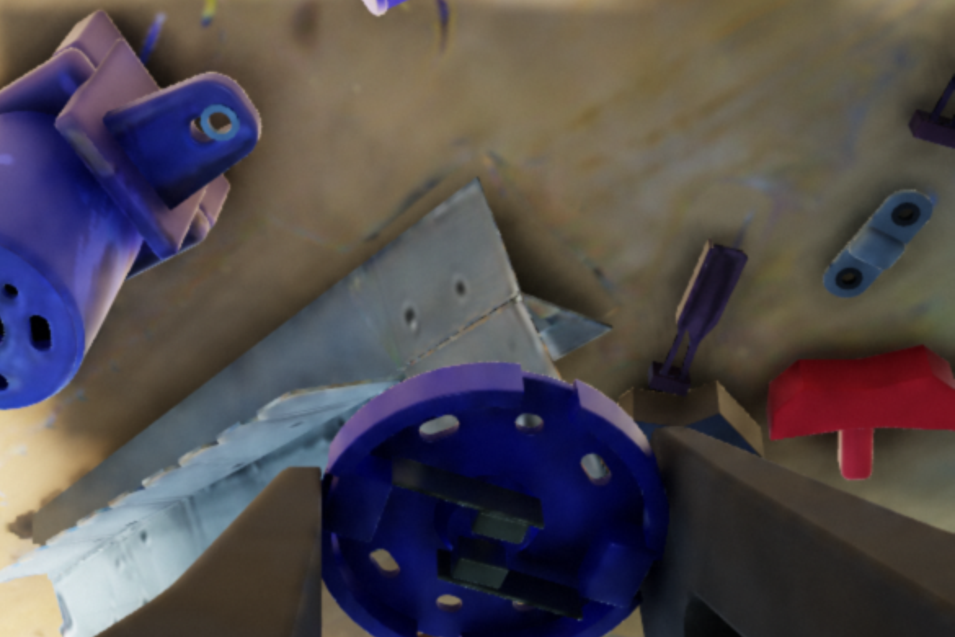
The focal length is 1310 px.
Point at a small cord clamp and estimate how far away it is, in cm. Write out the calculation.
Position in the image: (874, 247)
Endpoints: (834, 295), (922, 194)
Size in the image = sqrt((922 - 834)^2 + (295 - 194)^2) = 134 px
True size ≈ 1.9 cm
Depth = focal length * true size / size in the image = 1310 * 1.9 / 134 = 18.6 cm
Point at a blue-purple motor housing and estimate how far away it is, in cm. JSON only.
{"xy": [90, 201], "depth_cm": 17.0}
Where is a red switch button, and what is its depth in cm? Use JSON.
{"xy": [866, 397], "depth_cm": 19.2}
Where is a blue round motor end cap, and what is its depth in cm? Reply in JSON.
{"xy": [472, 477], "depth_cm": 10.0}
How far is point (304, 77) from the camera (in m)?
0.186
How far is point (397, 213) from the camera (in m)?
0.197
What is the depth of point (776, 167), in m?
0.182
